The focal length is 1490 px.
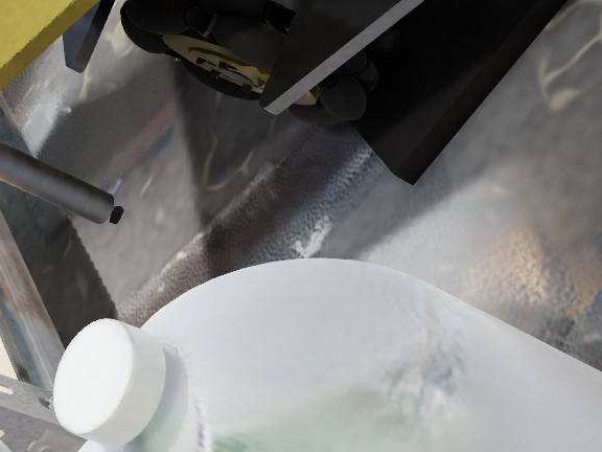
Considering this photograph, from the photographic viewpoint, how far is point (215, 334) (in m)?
0.570

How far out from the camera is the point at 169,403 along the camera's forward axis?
0.562 m

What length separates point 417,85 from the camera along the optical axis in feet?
3.074

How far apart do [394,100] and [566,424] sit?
362mm

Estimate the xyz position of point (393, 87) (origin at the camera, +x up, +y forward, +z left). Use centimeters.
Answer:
(8.8, 95.2, -5.9)

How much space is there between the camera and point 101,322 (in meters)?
0.564

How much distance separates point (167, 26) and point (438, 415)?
382mm

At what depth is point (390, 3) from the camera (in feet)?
2.553

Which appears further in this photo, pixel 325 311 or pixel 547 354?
pixel 547 354

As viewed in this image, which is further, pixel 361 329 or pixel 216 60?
pixel 216 60

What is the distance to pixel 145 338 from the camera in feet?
1.834

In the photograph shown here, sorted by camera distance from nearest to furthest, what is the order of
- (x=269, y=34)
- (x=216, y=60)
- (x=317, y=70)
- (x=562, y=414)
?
(x=562, y=414)
(x=317, y=70)
(x=269, y=34)
(x=216, y=60)

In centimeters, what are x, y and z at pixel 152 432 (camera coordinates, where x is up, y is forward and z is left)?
(-7.8, 56.3, 5.7)

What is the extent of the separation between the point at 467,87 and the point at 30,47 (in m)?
0.285

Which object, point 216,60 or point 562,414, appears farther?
point 216,60

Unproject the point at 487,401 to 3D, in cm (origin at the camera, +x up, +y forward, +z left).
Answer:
(-6.9, 58.8, -7.4)

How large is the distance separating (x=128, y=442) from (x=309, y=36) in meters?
0.326

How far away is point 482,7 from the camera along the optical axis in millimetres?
921

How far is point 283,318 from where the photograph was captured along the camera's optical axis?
1.885ft

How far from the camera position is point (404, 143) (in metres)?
0.926

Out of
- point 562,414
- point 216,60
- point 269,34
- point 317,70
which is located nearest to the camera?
point 562,414

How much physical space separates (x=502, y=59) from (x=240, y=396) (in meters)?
0.414

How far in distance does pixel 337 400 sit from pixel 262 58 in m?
0.345
